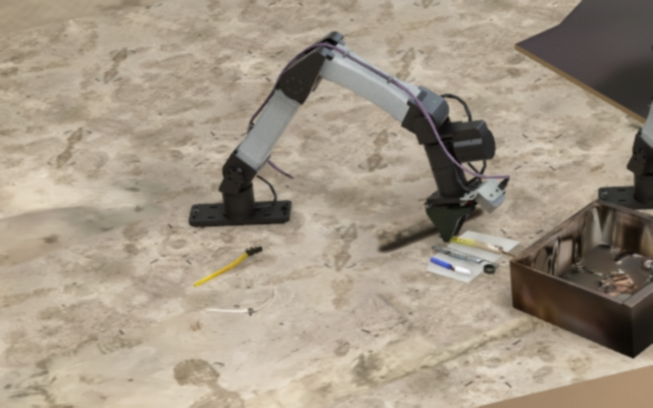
Depth reading at the spot at pixel x=594, y=257? Use m.
4.40
Report the depth value at the spot at pixel x=548, y=56. Use m.
5.13
depth from camera for the spot at pixel x=600, y=299
Use m.
4.12
